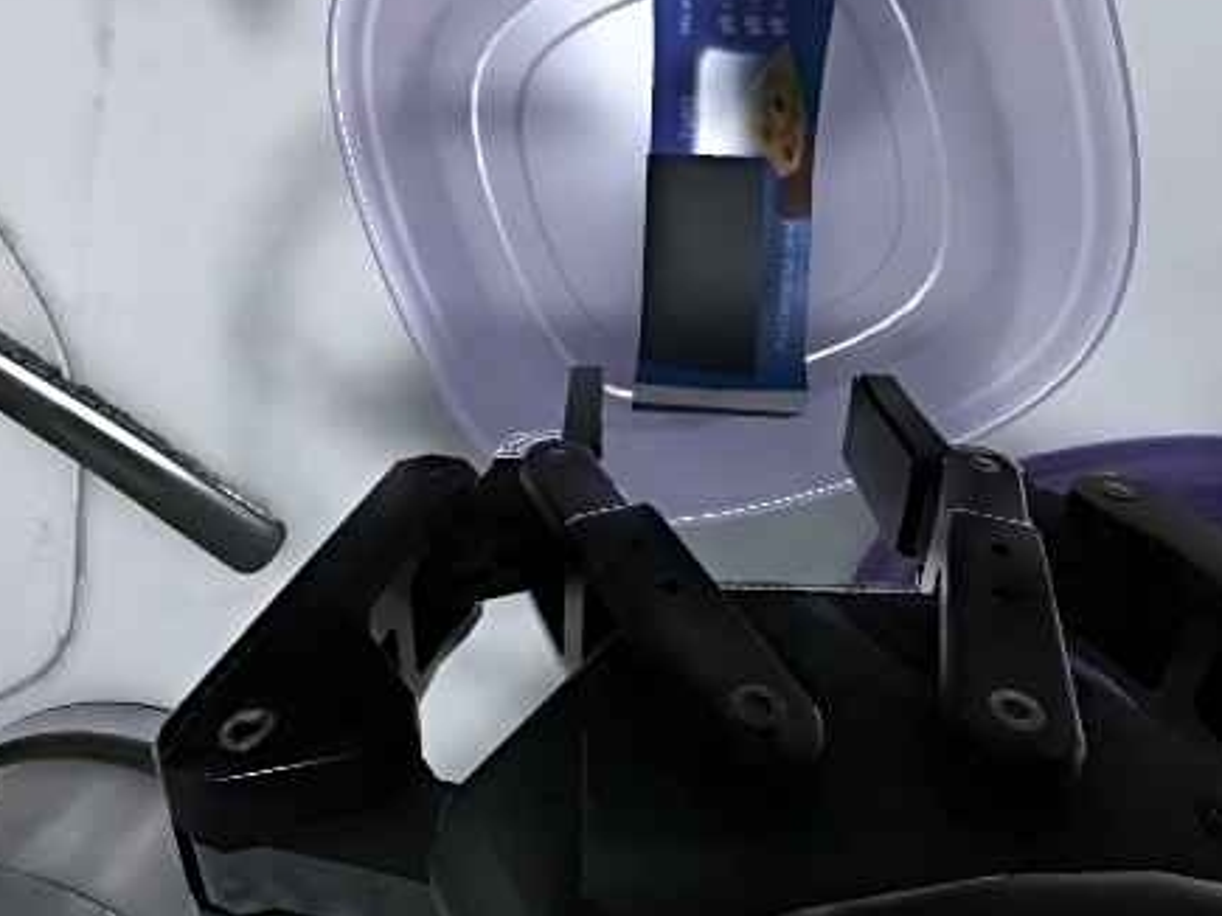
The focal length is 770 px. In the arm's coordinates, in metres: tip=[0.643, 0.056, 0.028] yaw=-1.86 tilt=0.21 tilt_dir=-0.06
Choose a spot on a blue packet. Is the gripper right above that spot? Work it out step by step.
Blue packet: at (759, 37)
Spot straight below the gripper: (707, 363)
Offset right in the image ≈ 0.009 m
Offset up in the image ≈ 0.086 m
Image right, in the arm's axes = (cos(yaw), sin(yaw)) = (cos(-1.86), sin(-1.86)) = (-0.285, -0.958)
Image up, in the arm's axes = (-sin(yaw), cos(yaw)) = (0.958, -0.285)
Move = offset right × image right + offset up × image up = 0.009 × (-0.285, -0.958) + 0.086 × (0.958, -0.285) = (0.080, -0.033) m
Goal = tip + move = (0.643, 0.056) + (0.080, -0.033) = (0.723, 0.023) m
Length of the move = √(0.080² + (-0.033)²) = 0.087 m
Lined up (within 0.02 m)? 0.087 ≥ 0.02, so no
